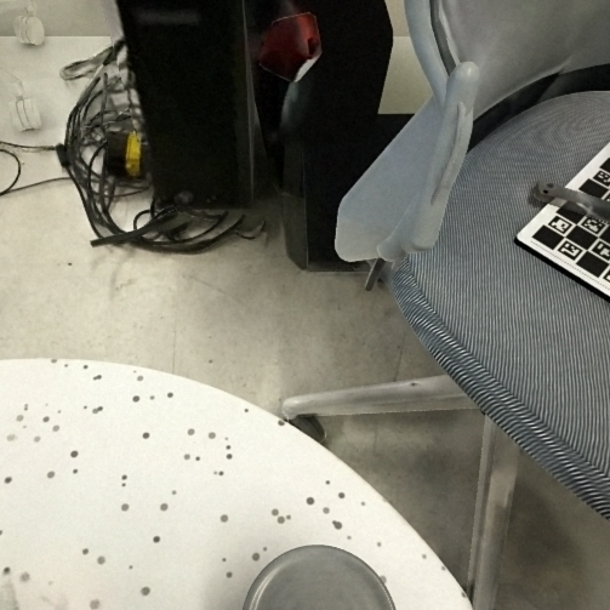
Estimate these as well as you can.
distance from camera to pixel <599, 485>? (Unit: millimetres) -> Depth: 370 millimetres.
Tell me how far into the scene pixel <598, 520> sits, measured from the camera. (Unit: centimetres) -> I'd say 76.4 centimetres.
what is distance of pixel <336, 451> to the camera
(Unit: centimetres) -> The camera is 80.6 centimetres from pixel <336, 451>.
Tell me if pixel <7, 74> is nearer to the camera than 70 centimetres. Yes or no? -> no
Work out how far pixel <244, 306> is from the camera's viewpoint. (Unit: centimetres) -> Maybe 96.5 centimetres.
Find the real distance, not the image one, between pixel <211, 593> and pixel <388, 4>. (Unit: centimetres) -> Somewhere around 174.5 centimetres.
